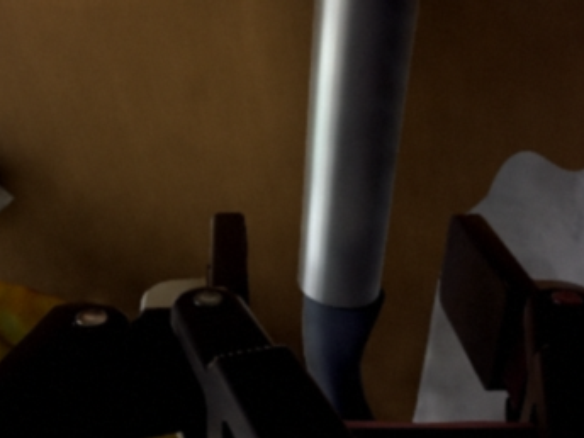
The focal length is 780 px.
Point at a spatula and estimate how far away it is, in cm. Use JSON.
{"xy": [369, 102], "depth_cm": 17.3}
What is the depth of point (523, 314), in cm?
13.4
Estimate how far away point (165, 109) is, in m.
0.22
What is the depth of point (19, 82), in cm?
21.5
